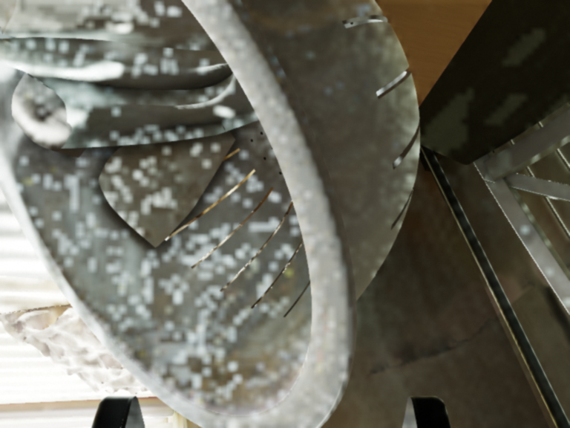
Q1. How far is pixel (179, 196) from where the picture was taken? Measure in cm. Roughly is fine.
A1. 36 cm

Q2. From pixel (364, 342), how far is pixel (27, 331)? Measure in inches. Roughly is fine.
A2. 26 in

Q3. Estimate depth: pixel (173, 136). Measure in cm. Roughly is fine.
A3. 35 cm

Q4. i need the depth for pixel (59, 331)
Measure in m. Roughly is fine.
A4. 0.60 m

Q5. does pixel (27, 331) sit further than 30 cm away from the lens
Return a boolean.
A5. True

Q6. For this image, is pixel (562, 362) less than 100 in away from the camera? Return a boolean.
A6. True

